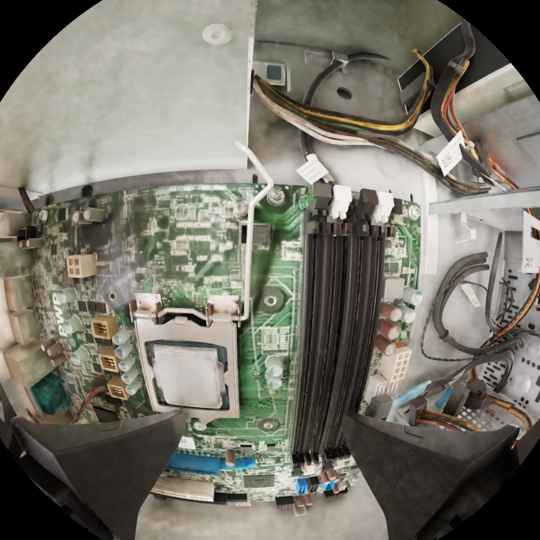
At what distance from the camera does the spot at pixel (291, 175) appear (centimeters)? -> The depth is 9.6 cm.
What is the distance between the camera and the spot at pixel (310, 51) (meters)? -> Maybe 0.087 m.
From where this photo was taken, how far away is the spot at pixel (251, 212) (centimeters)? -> Somewhere near 6.8 cm.
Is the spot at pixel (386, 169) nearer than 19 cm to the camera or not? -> Yes
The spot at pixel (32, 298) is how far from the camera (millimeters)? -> 78 mm or so.
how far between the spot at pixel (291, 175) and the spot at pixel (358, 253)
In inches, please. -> About 1.9 in, straight-line.
